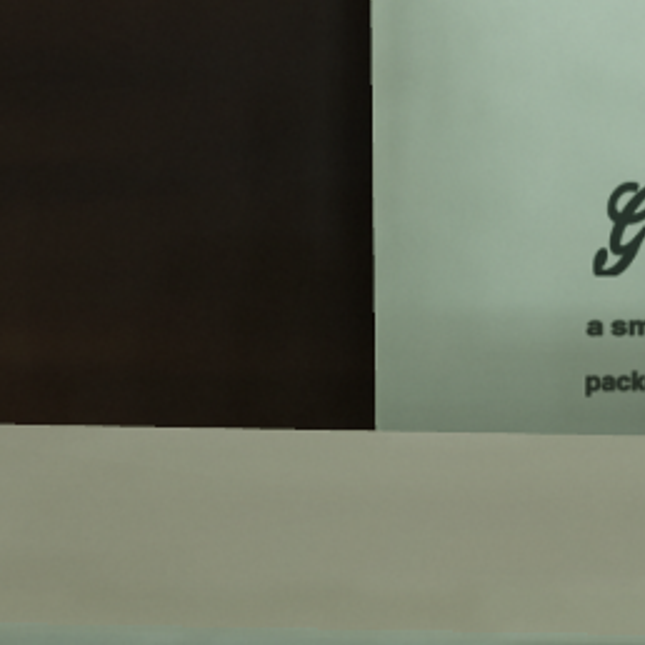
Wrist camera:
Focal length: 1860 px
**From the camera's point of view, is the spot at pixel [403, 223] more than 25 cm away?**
No.

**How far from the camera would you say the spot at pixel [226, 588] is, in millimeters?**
78 mm.

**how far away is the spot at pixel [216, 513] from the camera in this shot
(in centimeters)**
9.0 cm.

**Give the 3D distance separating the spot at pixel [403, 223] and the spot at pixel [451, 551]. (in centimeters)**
6.8 cm.

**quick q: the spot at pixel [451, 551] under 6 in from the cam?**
Yes.

